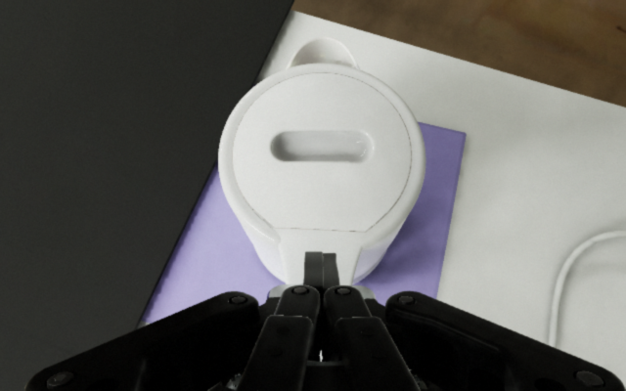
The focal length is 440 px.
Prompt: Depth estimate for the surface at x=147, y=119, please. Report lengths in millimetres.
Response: 449 mm.

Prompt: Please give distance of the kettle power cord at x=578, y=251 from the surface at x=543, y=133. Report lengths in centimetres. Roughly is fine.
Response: 13 cm.

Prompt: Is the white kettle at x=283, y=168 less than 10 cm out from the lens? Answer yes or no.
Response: No.

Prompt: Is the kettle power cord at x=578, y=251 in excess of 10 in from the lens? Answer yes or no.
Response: Yes.

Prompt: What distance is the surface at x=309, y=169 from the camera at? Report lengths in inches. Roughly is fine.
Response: 10 in.

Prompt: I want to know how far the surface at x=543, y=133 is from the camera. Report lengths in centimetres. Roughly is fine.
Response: 45 cm.

